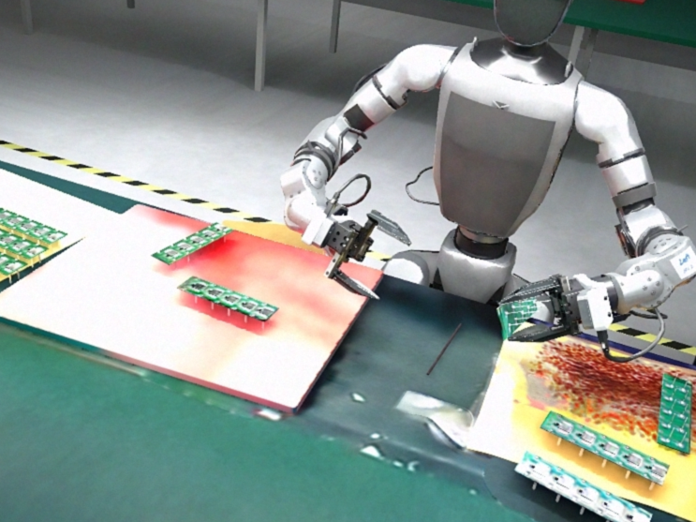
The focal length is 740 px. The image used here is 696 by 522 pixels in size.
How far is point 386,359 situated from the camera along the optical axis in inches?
42.61

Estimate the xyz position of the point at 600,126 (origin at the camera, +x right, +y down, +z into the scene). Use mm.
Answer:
(363, -194, 1065)

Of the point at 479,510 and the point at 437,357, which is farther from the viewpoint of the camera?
the point at 437,357

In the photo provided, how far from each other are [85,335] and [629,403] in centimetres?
76.5

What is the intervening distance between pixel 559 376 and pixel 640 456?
18.4 cm

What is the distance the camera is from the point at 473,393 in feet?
3.403

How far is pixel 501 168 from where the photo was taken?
1152mm

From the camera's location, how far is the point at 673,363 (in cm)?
114.7

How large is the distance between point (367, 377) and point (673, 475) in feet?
1.352

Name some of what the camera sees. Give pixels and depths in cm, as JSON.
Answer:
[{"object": "green circuit board", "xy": [181, 246], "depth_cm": 122.1}]

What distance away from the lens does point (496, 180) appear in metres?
1.172

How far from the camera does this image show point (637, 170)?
1063 mm

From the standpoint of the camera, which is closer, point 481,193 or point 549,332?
point 549,332

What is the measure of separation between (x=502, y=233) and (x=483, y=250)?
0.212 feet

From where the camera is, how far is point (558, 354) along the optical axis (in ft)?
3.681

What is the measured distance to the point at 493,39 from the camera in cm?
114.5

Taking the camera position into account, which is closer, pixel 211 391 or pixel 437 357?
pixel 211 391

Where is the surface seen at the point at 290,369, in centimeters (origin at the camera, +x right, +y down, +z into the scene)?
(-7.9, 14.9, 102.3)
